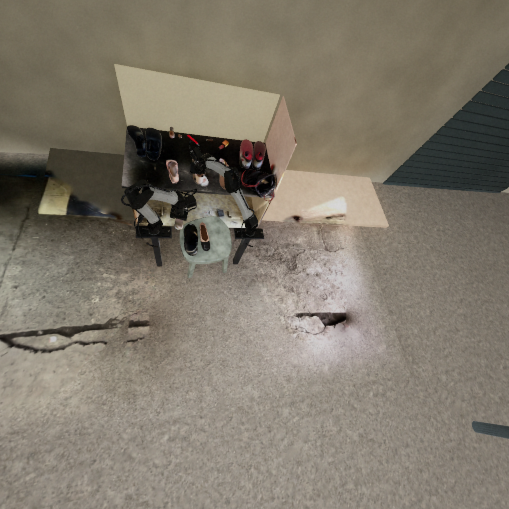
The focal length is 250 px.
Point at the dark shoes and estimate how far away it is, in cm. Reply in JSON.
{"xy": [155, 145], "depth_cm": 184.8}
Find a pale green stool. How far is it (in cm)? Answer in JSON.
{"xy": [222, 244], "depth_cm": 183.4}
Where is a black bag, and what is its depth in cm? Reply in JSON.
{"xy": [263, 188], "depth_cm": 191.8}
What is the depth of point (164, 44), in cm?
159.5
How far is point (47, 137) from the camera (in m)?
2.067
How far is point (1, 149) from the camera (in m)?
2.111
